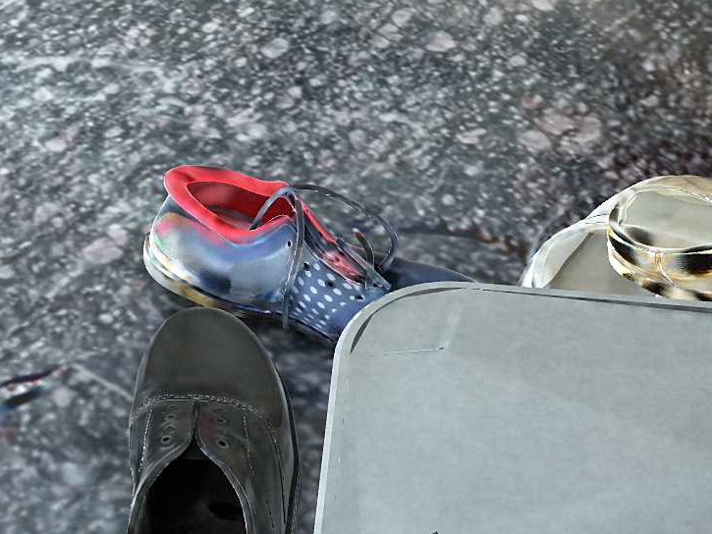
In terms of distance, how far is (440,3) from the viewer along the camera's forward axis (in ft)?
3.864

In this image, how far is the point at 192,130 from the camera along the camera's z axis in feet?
3.373

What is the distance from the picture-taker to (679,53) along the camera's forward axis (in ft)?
3.721

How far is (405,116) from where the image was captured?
3.453ft

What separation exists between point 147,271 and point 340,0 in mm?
377

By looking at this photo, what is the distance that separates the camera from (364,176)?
0.995m

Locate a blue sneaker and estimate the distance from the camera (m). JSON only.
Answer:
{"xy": [247, 245], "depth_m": 0.838}

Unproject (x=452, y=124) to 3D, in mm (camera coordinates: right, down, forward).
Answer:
(74, -110, 1047)

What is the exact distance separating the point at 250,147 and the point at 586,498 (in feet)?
1.923

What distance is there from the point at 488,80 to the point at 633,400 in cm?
61.4

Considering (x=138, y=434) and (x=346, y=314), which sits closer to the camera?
(x=138, y=434)

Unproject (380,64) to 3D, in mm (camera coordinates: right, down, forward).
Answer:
(20, -165, 1105)

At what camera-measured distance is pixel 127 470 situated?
0.781 metres

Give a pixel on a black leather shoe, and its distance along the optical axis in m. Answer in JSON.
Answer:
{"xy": [189, 533], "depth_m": 0.729}

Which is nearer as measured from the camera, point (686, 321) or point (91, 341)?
point (686, 321)

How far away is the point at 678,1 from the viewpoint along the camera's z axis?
1.196m

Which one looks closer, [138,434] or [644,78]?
[138,434]

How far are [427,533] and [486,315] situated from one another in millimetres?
112

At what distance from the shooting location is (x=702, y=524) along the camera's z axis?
0.472m
